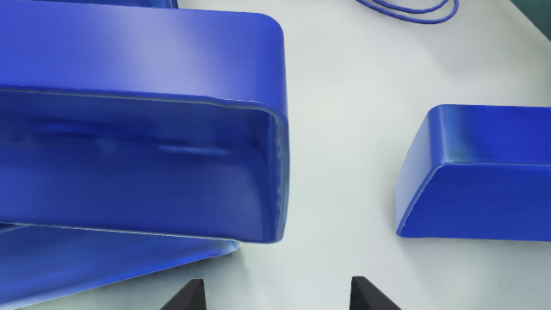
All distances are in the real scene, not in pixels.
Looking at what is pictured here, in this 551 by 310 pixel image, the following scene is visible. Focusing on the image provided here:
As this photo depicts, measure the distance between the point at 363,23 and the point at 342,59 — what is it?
42mm

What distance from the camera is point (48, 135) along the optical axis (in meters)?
0.171

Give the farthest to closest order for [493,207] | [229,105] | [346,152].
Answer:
[346,152] > [493,207] > [229,105]

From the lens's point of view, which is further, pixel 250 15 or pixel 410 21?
pixel 410 21

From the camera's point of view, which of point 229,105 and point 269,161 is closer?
point 229,105

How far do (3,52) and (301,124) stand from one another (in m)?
0.199

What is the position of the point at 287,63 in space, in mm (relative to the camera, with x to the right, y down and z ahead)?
(8, -64, 316)

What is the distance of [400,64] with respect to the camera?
0.316 metres

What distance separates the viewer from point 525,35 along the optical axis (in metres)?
0.332

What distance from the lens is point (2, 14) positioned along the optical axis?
0.372ft

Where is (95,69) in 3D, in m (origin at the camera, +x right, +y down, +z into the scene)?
(-0.040, -0.019, 0.102)

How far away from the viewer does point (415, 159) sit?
0.212 meters

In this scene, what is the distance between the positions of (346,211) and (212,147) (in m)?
0.112

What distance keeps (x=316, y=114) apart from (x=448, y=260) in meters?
0.116

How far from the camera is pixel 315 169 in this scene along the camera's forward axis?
0.269m

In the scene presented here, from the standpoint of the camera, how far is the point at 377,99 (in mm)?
299

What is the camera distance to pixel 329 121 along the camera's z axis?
289mm

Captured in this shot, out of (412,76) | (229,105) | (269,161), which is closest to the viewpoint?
(229,105)

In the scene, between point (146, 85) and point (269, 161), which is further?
point (269, 161)

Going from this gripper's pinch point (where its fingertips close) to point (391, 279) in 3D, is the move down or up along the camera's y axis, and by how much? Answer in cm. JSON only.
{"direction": "down", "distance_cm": 2.9}

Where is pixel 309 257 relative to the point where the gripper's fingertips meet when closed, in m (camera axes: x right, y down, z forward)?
(0.017, 0.019, 0.127)

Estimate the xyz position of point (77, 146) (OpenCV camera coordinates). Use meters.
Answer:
(-0.075, -0.003, 0.172)

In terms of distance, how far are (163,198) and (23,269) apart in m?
0.115

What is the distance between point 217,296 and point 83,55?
0.512ft

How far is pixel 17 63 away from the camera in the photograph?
10.3cm

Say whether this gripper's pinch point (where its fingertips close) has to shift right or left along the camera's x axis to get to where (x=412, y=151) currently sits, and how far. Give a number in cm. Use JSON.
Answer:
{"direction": "right", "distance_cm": 6.5}

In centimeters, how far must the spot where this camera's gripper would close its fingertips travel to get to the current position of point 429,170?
10.3
